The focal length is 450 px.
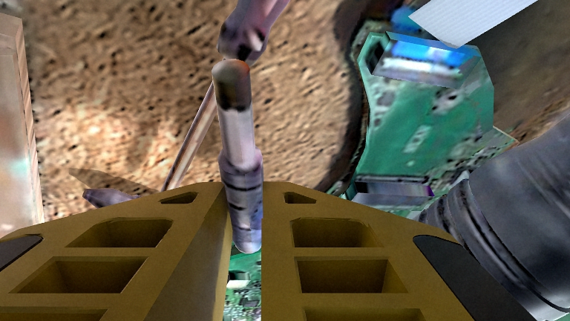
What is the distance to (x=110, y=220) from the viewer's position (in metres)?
0.065

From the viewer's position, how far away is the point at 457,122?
0.344 ft

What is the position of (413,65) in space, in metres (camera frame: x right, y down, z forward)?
(0.025, -0.018, 0.086)

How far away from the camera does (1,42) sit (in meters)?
0.065

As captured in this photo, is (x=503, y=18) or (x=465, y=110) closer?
(x=503, y=18)

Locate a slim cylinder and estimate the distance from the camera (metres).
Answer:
(235, 135), 0.072 metres

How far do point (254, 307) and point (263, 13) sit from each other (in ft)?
0.371

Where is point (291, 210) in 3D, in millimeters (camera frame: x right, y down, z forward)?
(1, 8, 68)

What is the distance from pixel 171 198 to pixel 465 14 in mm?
60

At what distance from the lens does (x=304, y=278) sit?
2.16 inches

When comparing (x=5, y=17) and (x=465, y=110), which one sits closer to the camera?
(x=5, y=17)

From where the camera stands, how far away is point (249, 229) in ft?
0.297

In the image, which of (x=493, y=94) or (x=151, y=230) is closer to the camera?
(x=151, y=230)

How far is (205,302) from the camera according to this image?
6.8 centimetres

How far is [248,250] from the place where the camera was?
3.86 inches

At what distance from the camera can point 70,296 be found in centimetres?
4.5

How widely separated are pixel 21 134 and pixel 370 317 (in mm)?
65
